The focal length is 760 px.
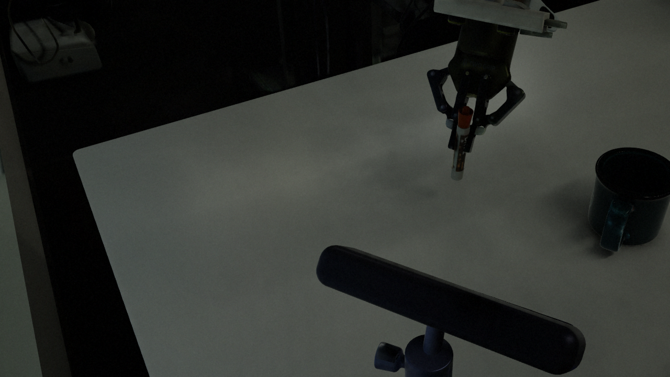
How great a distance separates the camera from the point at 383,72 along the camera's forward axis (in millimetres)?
1369

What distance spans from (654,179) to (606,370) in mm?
295

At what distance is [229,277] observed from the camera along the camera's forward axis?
3.284 ft

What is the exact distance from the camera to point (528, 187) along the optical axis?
1.112m

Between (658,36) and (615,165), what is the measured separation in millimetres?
518

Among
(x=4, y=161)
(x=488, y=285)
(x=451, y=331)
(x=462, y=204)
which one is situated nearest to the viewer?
(x=451, y=331)

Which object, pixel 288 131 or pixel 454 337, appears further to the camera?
pixel 288 131

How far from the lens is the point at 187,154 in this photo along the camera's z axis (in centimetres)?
120.9

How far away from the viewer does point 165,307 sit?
38.08 inches

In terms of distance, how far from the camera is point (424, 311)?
46.7 centimetres

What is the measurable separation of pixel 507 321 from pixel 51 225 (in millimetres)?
2148

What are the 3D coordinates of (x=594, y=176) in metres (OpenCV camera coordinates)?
(0.384, -0.018, 1.124)

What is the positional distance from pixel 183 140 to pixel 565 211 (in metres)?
0.606

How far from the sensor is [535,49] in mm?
1405

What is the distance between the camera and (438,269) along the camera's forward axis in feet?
3.265

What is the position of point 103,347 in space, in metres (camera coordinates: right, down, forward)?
(-0.603, 0.415, 1.982)

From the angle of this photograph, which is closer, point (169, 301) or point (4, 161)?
point (169, 301)
